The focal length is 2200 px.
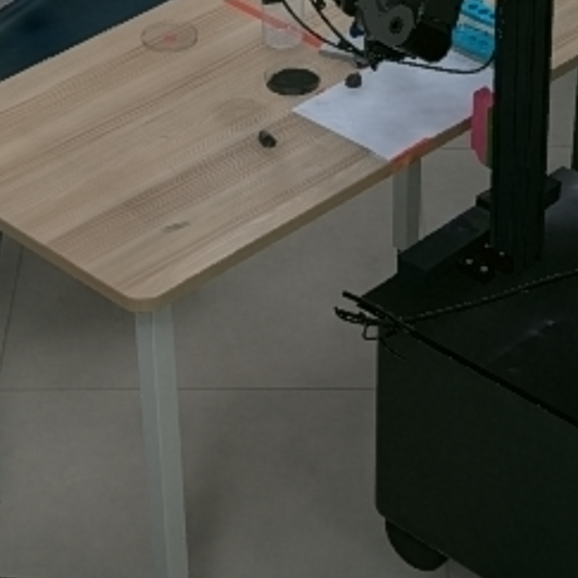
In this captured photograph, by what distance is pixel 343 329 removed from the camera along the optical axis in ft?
13.585

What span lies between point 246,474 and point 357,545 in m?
0.262

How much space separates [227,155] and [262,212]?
16.0cm

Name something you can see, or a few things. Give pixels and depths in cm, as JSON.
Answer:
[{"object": "clear petri dish", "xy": [174, 39], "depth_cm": 353.0}]

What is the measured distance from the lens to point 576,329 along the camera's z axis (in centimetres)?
326.3

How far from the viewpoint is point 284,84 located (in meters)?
3.409

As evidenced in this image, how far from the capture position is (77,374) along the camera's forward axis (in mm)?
4044

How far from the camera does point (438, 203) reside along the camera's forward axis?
447.4 centimetres

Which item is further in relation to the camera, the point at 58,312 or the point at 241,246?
the point at 58,312

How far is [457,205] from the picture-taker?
4466 mm

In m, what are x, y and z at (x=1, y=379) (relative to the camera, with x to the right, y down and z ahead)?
(-0.530, 0.167, 4.036)

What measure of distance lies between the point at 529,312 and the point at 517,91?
1.104 ft

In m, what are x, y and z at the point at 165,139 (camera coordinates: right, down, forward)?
(-0.185, -0.225, 3.292)

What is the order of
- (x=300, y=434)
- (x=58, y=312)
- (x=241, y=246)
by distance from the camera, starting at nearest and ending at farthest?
1. (x=241, y=246)
2. (x=300, y=434)
3. (x=58, y=312)

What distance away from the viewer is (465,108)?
131.72 inches

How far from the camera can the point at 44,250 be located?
3.083 meters

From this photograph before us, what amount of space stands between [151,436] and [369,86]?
653 mm
